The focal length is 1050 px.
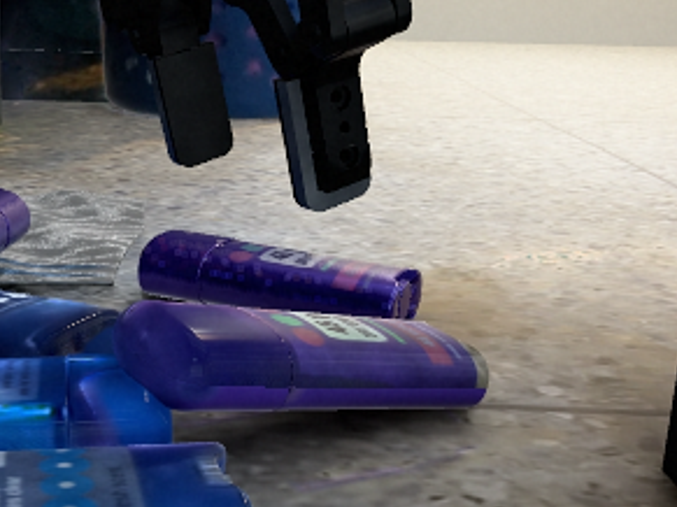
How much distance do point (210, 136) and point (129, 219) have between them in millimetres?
327

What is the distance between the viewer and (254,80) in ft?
3.994

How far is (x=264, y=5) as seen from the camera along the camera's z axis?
0.879ft

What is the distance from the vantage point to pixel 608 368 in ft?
1.458

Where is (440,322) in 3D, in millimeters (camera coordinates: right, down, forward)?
(47, 32, 495)

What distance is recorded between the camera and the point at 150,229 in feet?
2.153

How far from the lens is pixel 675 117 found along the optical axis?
146.2 centimetres

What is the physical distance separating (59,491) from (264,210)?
49.3cm

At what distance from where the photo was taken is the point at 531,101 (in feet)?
5.332

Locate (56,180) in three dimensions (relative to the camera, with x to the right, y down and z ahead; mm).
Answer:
(-222, -58, 810)

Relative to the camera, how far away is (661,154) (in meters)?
1.096

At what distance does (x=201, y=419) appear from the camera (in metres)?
0.363

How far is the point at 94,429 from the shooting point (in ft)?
0.973

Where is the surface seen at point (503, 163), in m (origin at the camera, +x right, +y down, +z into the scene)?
(0.148, -0.081, 0.992)
